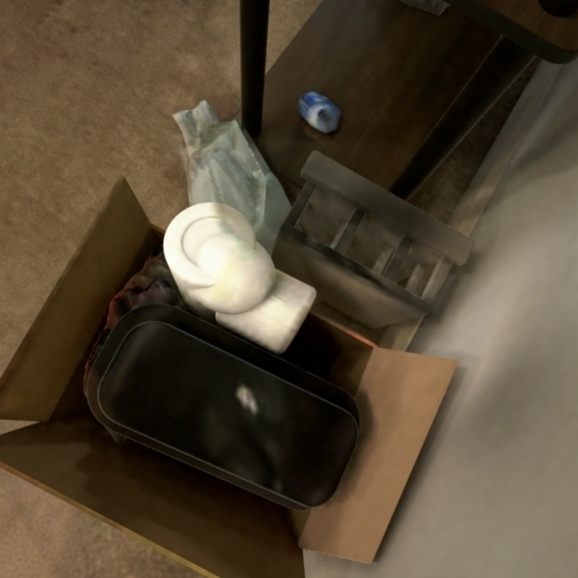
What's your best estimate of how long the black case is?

Around 21.0 centimetres long.

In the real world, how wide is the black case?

The black case: about 10.6 centimetres.

